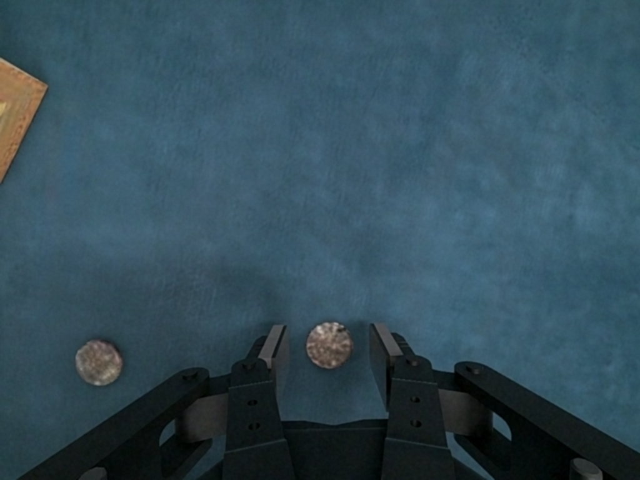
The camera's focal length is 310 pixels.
- Out of the surface at 421,357 and the surface at 550,430, which one is the farther away?
= surface at 421,357
- Estimate depth: the surface at 110,477. Give it in centimeters. A rough figure will do.
= 7
- How much distance separates the camera from the surface at 164,463, in centimeters? A rough figure will do.
= 9
- From where this photo was taken, how far away is the surface at 520,400, in centimeters? A rough figure will do.
= 8
